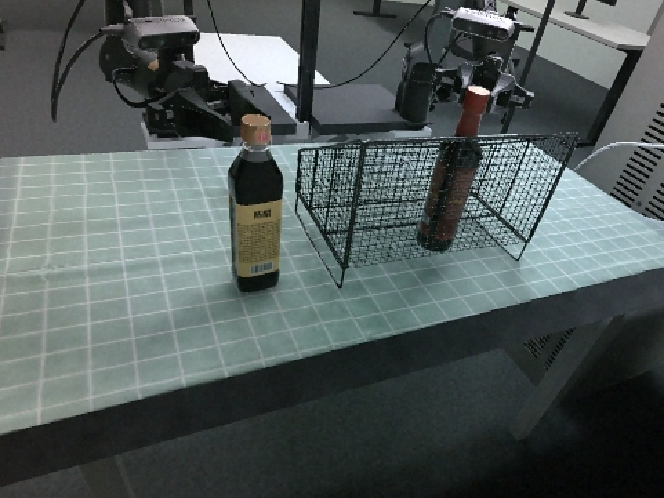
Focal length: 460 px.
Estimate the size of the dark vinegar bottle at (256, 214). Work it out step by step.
Actual size ≈ 24.0 cm
Endpoints: (256, 114), (256, 290)
Size in the image = 290 - 114 = 176 px
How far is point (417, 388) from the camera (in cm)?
154.6
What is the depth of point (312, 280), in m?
0.709
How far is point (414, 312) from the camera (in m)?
0.694
